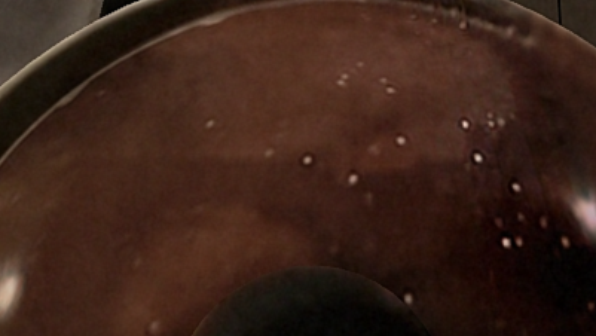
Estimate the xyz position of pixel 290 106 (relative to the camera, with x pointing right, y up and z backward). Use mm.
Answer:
(-2, 15, -152)

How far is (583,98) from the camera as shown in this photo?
0.524ft

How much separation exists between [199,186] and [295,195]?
0.022 meters

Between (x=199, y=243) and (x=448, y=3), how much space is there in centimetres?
9.4

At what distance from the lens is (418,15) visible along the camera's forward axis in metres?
0.170

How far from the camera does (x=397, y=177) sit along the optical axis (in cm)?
14.1

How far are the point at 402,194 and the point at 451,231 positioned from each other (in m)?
0.013

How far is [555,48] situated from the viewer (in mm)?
164

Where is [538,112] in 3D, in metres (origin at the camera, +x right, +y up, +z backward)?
(0.061, 0.014, -0.154)

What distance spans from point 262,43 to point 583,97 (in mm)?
86

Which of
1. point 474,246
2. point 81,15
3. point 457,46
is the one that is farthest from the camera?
point 81,15

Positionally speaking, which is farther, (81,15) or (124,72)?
(81,15)

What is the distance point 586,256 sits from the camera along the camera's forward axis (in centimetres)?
13.7

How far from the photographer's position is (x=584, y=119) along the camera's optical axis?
15.6cm

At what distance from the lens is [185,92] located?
0.522ft

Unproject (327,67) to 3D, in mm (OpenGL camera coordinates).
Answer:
(8, 26, -158)

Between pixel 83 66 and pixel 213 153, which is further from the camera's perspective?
pixel 83 66

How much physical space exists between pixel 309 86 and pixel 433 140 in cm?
3.3

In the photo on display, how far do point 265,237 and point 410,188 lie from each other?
0.112 ft

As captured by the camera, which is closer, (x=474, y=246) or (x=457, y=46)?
(x=474, y=246)

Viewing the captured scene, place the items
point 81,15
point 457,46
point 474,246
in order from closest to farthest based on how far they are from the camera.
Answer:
point 474,246 < point 457,46 < point 81,15

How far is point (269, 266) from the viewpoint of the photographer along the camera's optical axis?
13.4cm

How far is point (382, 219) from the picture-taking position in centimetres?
13.7
